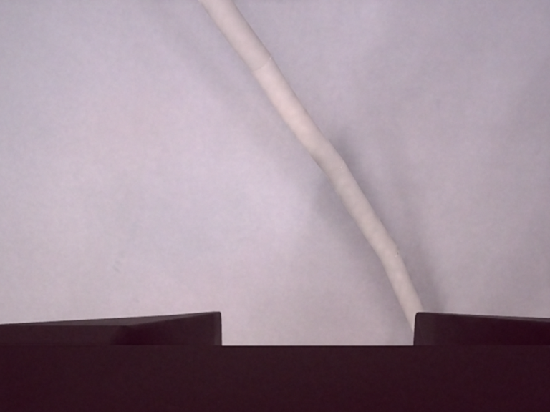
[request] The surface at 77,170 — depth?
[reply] The depth is 19.1 cm.
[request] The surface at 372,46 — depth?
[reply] The depth is 17.1 cm.
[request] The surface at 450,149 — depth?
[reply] The depth is 18.5 cm.
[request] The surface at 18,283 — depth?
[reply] The depth is 21.0 cm.
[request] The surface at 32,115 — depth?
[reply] The depth is 18.3 cm.
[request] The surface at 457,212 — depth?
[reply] The depth is 19.4 cm.
